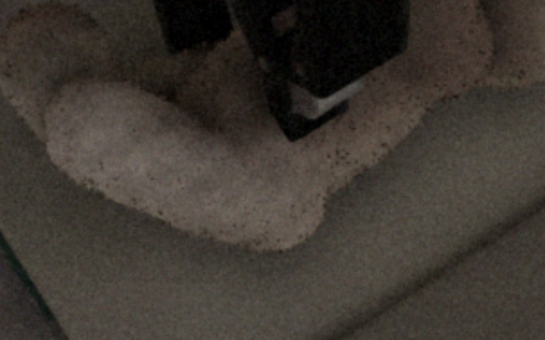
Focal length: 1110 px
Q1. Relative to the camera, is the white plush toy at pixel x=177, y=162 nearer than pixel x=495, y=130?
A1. yes

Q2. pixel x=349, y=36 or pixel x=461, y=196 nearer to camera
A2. pixel x=349, y=36

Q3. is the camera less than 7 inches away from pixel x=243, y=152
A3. no

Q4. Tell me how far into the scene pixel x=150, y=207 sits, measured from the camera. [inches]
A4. 12

